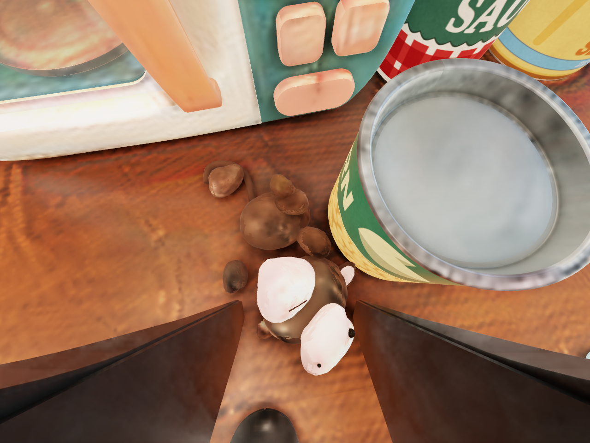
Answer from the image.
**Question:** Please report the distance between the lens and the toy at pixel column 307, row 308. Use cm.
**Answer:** 7.2 cm

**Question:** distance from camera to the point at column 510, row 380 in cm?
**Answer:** 2.8 cm

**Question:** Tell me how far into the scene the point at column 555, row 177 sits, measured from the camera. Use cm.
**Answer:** 6.2 cm

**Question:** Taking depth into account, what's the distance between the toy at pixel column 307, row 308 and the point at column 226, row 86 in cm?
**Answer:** 9.6 cm

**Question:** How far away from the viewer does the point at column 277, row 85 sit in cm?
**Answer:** 9.4 cm

